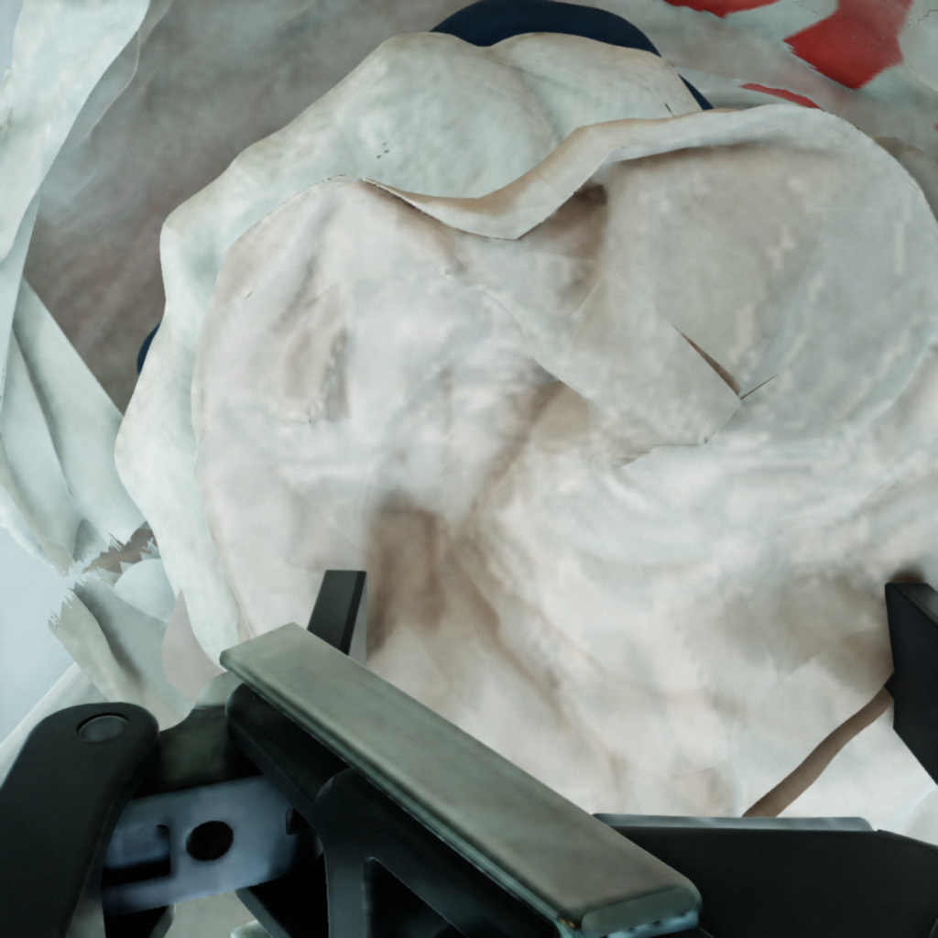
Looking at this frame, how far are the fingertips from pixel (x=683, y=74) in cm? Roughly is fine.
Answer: 16
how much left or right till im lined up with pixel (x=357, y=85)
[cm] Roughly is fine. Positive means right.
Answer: -5
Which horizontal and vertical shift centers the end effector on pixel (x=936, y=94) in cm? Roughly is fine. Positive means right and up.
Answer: [+10, +9]
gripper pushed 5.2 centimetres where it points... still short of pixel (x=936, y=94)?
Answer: Yes
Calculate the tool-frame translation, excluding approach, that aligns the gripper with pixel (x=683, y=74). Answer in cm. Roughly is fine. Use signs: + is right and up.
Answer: [+4, +10]
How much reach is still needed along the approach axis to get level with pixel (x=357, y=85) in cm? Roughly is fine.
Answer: 5
